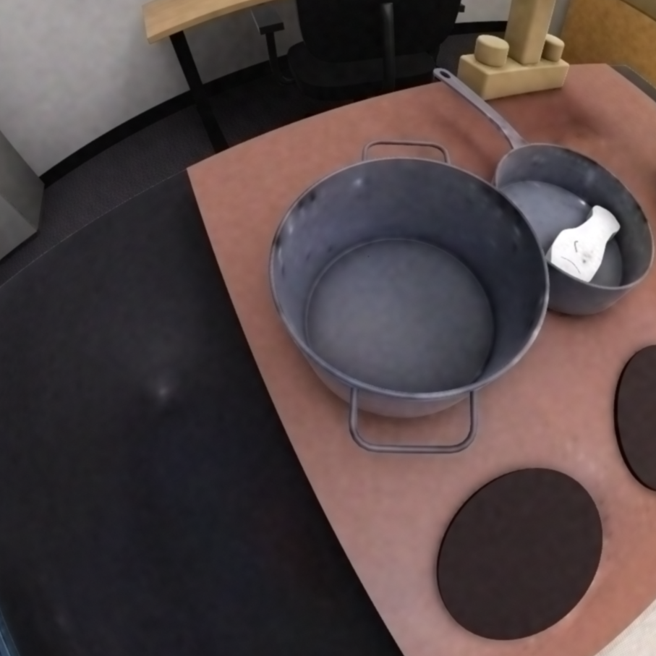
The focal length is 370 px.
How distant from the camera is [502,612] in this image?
134 millimetres

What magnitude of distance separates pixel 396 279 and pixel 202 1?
1447 mm

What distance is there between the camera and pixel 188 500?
21.6 centimetres

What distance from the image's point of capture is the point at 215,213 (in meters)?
0.254

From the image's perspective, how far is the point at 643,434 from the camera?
0.157 m

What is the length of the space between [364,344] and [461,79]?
296 millimetres

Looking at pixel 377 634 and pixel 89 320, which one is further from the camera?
pixel 89 320

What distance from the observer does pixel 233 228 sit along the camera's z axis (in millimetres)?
246

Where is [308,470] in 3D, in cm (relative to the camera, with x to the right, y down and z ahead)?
(-1.0, 7.4, 18.0)

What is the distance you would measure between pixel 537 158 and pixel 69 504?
44.5 cm

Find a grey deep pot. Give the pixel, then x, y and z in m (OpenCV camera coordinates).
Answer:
(377, 245), at (0.030, -0.051, 0.220)

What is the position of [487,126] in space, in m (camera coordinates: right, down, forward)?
(0.143, -0.180, 0.270)

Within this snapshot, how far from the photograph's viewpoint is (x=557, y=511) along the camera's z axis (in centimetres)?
15.1

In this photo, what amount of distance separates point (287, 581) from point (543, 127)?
1.397 feet

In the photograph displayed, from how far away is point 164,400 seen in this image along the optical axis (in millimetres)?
245

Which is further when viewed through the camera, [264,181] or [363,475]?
[264,181]

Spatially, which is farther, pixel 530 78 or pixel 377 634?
pixel 530 78

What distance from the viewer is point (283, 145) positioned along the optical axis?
0.910 feet
